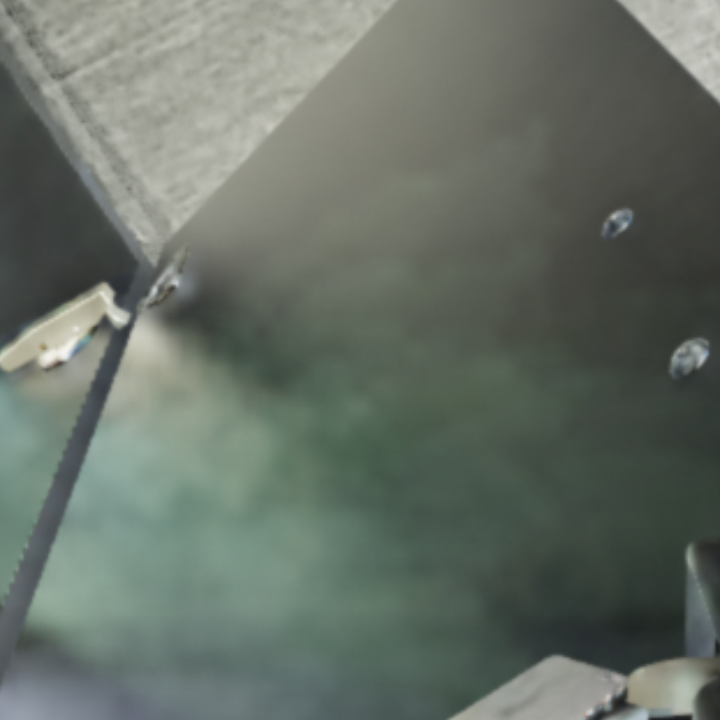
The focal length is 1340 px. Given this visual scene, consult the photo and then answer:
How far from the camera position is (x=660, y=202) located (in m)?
0.306

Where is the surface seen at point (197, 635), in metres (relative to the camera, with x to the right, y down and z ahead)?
(-0.041, 0.072, 0.362)

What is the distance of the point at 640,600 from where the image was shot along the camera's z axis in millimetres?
213

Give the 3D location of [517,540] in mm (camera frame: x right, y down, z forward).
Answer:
(31, 35, 258)

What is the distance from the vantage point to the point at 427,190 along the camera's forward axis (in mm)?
471

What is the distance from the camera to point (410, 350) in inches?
14.80

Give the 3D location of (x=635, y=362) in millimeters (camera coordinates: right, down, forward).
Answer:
(56, 0, 265)

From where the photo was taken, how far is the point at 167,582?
412 millimetres

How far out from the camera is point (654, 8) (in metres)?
0.902

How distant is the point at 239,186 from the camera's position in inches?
31.34

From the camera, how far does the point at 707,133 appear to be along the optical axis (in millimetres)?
311

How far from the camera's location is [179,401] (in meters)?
0.554

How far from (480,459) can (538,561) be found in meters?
0.051

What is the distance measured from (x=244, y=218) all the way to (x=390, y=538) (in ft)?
1.410
